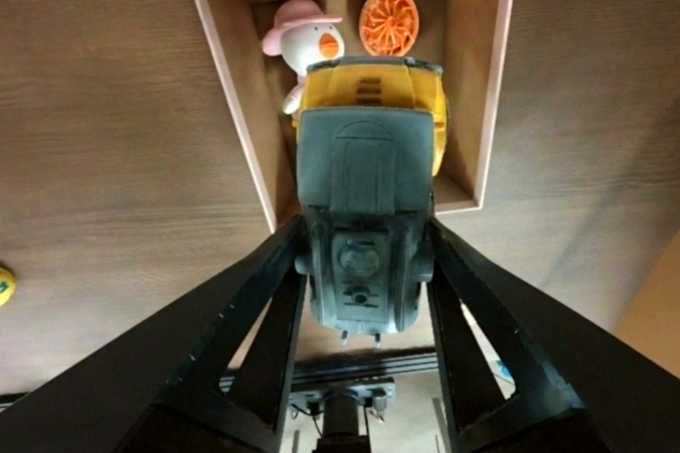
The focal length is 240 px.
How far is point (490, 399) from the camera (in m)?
0.069
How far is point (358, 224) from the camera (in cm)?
7.0
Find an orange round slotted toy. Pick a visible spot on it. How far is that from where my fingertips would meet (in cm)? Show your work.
Where the fingertips would meet: pixel (365, 227), depth ≈ 10.0 cm
Orange round slotted toy: pixel (390, 16), depth ≈ 19.5 cm
Forward = object depth − fingertip depth = 19.5 − 10.0 = 9.5 cm
Right of the fingertips ≈ 2.3 cm
Down from the fingertips ≈ -16.1 cm
Total distance = √(forward² + right² + down²) = √(9.5² + 2.3² + (-16.1)²) = 18.8 cm
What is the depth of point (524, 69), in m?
0.255
